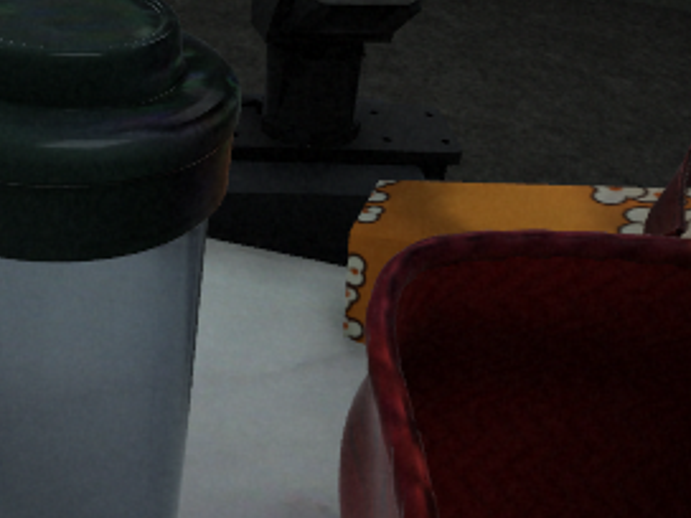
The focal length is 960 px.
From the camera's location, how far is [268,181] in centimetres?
58.1

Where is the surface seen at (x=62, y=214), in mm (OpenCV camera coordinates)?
(-56, -9, 188)

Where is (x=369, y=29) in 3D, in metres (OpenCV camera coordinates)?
(0.014, -0.135, 0.555)

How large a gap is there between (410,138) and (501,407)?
0.379 m

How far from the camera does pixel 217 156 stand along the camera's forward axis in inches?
8.18

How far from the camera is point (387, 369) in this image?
0.591 ft

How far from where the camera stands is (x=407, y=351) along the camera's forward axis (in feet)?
0.801

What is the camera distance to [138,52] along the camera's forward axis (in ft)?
0.627

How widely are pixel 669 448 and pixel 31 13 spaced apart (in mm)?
209

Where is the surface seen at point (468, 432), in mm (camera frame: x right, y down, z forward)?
(34, 48, 273)

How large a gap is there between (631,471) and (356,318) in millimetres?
188

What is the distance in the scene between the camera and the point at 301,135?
0.594 m

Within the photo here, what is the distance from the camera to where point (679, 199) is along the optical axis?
276 mm

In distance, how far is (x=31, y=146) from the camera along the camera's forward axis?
0.586ft

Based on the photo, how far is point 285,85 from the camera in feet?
1.925
